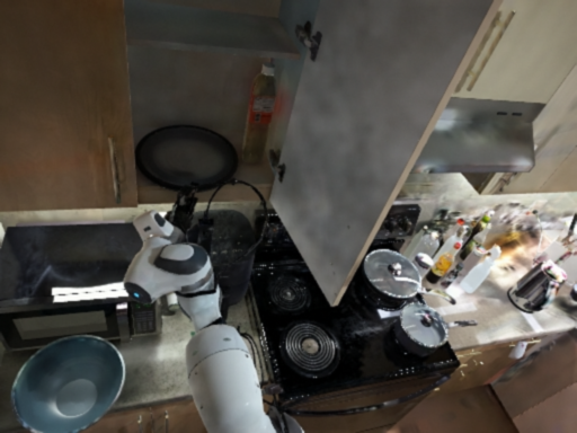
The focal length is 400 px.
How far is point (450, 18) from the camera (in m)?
0.570
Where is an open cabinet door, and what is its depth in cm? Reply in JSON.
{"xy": [360, 68], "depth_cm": 75.8}
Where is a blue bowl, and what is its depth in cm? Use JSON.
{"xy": [82, 385], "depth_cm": 128.3}
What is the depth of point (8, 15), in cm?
69.8
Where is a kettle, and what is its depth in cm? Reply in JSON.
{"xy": [526, 291], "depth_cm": 187.6}
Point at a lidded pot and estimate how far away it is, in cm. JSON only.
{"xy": [418, 315], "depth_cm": 156.5}
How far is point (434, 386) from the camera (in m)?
1.567
